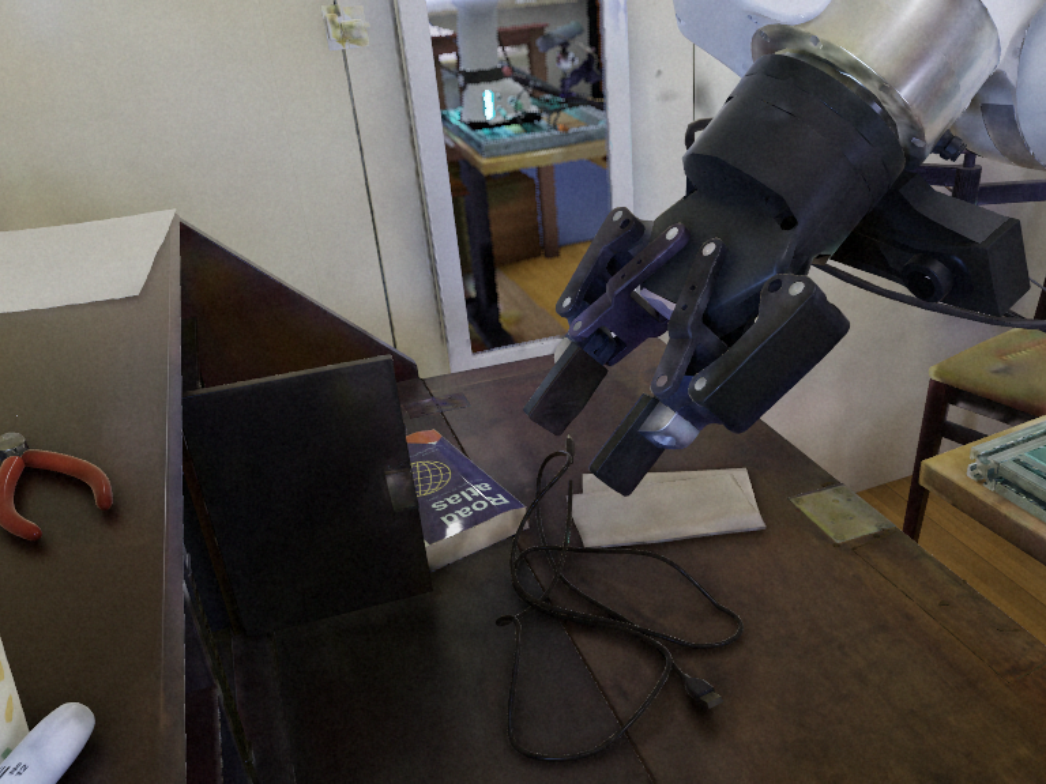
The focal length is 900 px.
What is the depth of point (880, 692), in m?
0.651
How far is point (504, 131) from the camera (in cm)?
150.8
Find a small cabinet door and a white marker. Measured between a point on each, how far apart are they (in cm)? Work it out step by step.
Small cabinet door: pixel (260, 467), depth ≈ 66.4 cm
White marker: pixel (33, 762), depth ≈ 29.3 cm
Gap across the image ≈ 8.7 cm
Depth gap = 66.4 − 29.3 = 37.1 cm
Distance = √(gap across the image² + depth gap²) = √(8.7² + 37.1²) = 38.1 cm
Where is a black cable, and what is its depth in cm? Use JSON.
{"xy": [698, 688], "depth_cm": 63.9}
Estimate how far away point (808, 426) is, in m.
2.087
